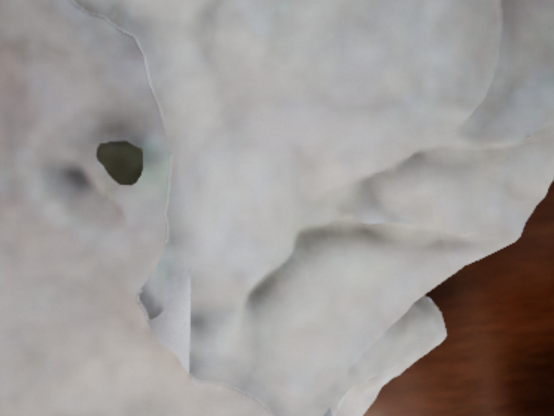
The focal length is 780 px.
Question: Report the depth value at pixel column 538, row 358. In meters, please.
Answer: 0.172 meters from the camera.

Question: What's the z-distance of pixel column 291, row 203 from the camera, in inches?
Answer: Its depth is about 3.9 inches.

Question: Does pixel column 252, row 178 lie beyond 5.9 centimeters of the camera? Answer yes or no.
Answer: Yes.

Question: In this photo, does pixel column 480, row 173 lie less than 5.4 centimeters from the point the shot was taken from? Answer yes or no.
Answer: No.

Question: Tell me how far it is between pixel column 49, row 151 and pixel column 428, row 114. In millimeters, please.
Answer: About 48 millimeters.

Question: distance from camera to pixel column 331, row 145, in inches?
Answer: 3.7 inches, roughly.

